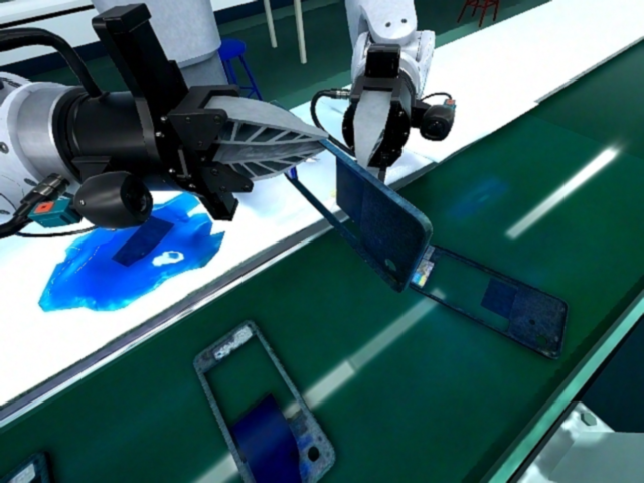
depth of the dark blue rectangular sheet at pixel (263,431)
The depth is 243 mm.
Let me know whether the spot at (170,181) is farther from the camera than 80 mm. Return a boolean.
true
What's the distance to the spot at (115,324) from the camera position?
I'd estimate 299 mm.
For this image, determine the depth of the spot at (353,3).
Depth: 342 mm.
